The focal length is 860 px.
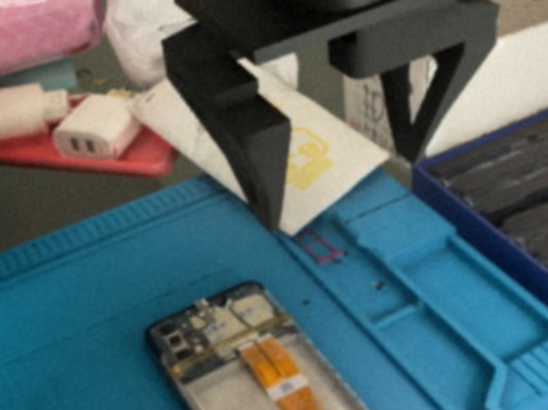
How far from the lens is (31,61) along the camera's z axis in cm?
66.9

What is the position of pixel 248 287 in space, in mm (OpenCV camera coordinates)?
(-15, 47, 497)

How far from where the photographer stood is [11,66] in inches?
26.15

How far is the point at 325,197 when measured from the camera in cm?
54.6

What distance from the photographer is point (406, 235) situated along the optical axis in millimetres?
519

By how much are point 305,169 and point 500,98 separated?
13.9 centimetres

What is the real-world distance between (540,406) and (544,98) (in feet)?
0.81

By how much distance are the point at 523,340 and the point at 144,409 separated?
202mm

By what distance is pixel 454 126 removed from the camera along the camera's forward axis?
561 mm

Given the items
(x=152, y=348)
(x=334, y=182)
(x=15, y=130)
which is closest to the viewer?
(x=152, y=348)

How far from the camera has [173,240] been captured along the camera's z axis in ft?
1.81

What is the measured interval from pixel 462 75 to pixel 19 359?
287 millimetres

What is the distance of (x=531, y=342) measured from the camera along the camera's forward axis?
45.8 cm

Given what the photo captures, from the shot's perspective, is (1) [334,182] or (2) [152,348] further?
(1) [334,182]

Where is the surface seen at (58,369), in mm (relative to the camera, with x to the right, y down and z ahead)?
(-116, 89, 473)

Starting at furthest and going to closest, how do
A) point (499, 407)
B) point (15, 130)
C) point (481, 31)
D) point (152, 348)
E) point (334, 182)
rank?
1. point (15, 130)
2. point (334, 182)
3. point (152, 348)
4. point (499, 407)
5. point (481, 31)

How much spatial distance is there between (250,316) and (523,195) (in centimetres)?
18.8

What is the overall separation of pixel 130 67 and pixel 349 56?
38.4 cm

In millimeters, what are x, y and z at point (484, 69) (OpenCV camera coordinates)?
(135, -87, 546)

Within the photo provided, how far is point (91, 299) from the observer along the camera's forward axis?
0.51 meters

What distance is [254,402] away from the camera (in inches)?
17.29

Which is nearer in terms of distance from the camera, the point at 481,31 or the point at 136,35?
the point at 481,31
